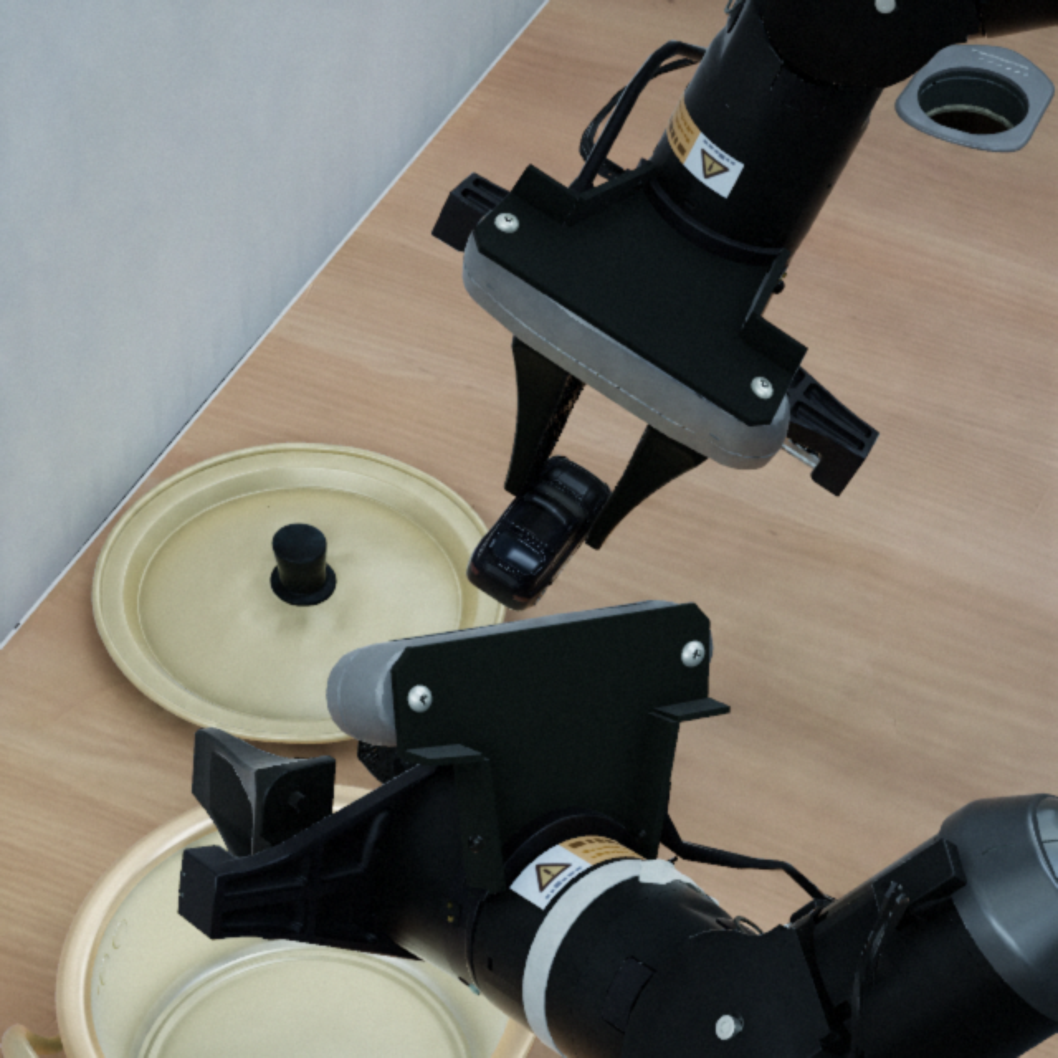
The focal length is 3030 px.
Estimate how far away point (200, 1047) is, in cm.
108.0
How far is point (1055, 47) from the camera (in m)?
1.529
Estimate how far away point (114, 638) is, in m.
1.206
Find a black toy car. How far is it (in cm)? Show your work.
Position in the image: (523, 552)
Edges: (506, 509), (571, 558)
Size in the image = √((571 − 506)² + (558 − 509)²) = 81 px
Actual size ≈ 3.0 cm
Depth = focal length × actual size ÷ size in the image = 3030 × 3.0 ÷ 81 = 112.2 cm
